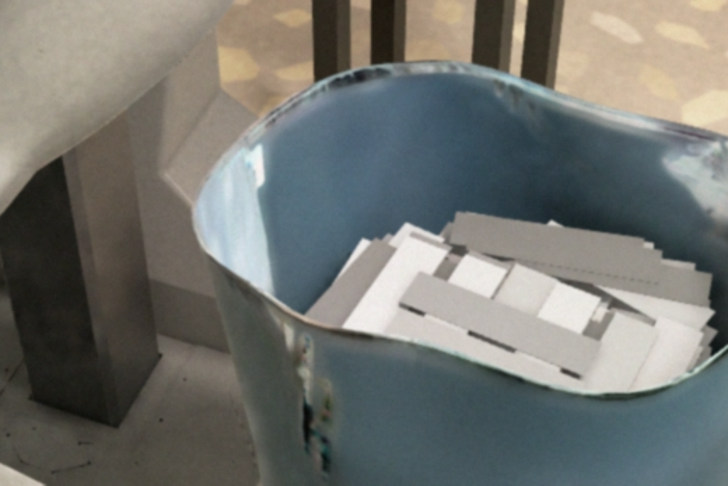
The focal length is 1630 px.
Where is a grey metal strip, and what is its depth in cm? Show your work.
Position in the image: (423, 289)
Endpoints: (408, 285), (593, 359)
Size in pixels = √((593 - 408)² + (359 - 285)²) = 199 px
Actual size ≈ 15.2 cm
Depth = focal length · actual size / size in pixels = 1630 · 15.2 / 199 = 124.5 cm
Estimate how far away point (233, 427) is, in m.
1.924
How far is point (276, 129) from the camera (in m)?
1.204
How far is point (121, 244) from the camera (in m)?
1.788
